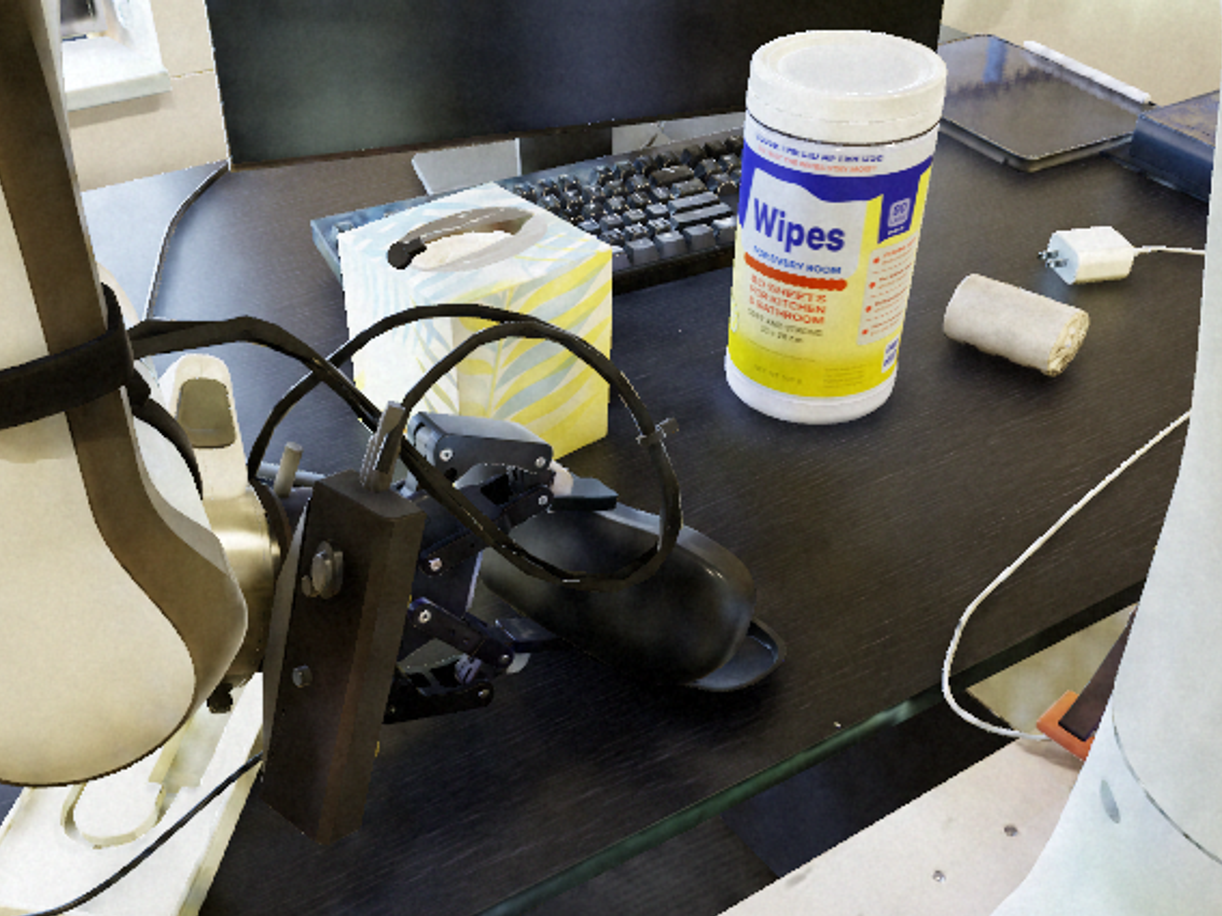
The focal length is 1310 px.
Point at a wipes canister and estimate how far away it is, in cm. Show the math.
Pixel: (798, 242)
Edge pixels: (809, 424), (852, 30)
Apparent span = √((852 − 809)² + (424 − 30)²) = 396 px
Actual span ≈ 23.0 cm
Depth = focal length × actual span ÷ apparent span = 1310 × 23.0 ÷ 396 = 76.1 cm
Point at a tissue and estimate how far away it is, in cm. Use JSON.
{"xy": [445, 251], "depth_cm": 72.9}
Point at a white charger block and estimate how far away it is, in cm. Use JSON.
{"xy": [1091, 248], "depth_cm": 93.5}
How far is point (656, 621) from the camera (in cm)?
58.1
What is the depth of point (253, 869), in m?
0.564
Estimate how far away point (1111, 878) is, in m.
0.352
